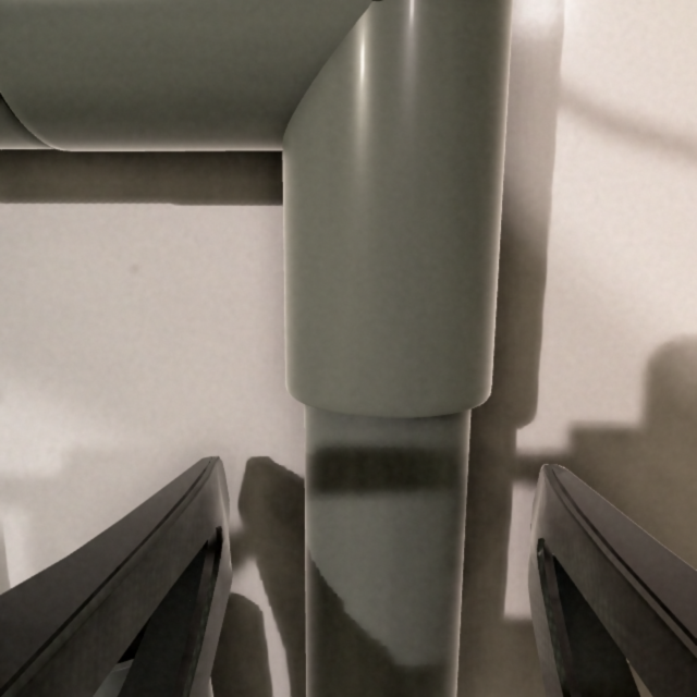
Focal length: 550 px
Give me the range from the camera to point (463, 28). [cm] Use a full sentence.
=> Looking through the camera, point (463, 28) is about 6.6 centimeters away.
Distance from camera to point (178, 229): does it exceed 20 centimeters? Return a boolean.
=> false
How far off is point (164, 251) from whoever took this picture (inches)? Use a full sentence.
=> From where the picture was taken, point (164, 251) is about 4.1 inches away.
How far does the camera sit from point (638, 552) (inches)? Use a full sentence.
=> Point (638, 552) sits 2.7 inches from the camera.
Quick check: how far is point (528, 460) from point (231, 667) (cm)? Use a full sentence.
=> The distance separating point (528, 460) and point (231, 667) is roughly 7.7 centimeters.
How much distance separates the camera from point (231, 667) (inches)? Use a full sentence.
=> From the viewpoint of this photo, point (231, 667) is 4.7 inches away.
